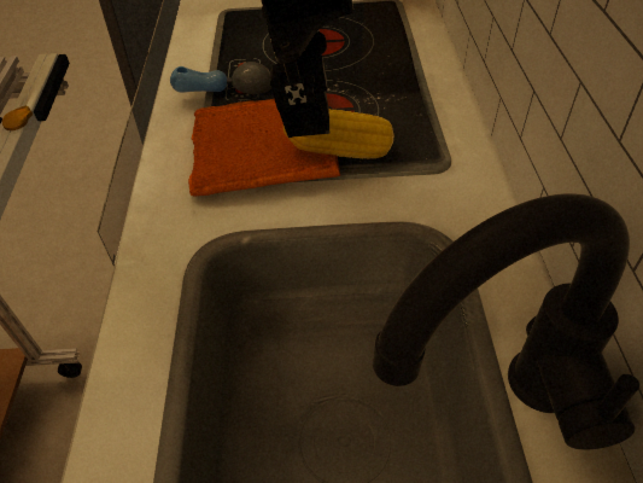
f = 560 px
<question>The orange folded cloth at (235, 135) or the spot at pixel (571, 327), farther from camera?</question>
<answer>The orange folded cloth at (235, 135).</answer>
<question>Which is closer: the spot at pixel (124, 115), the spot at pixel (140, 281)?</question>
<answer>The spot at pixel (140, 281).</answer>
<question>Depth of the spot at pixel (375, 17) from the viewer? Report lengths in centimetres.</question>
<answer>57.0 cm.</answer>
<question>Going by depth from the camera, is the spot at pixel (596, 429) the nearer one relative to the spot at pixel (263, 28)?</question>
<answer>Yep.</answer>
